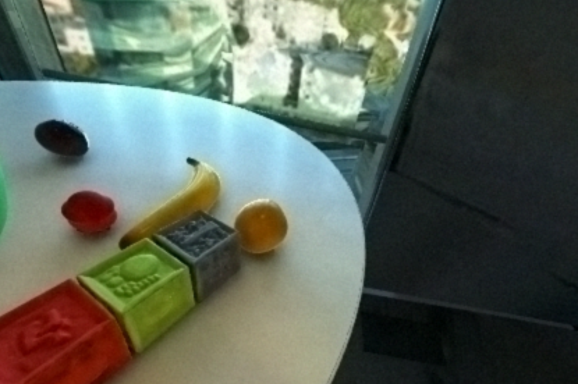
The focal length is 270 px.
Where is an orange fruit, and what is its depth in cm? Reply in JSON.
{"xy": [256, 216], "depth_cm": 27.7}
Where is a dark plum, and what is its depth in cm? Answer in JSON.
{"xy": [61, 141], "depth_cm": 37.4}
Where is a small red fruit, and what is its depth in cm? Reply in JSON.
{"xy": [82, 206], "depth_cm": 26.9}
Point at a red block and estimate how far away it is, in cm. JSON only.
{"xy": [66, 333], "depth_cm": 16.6}
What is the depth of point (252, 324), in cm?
24.2
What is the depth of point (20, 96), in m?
0.546
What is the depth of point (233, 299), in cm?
25.9
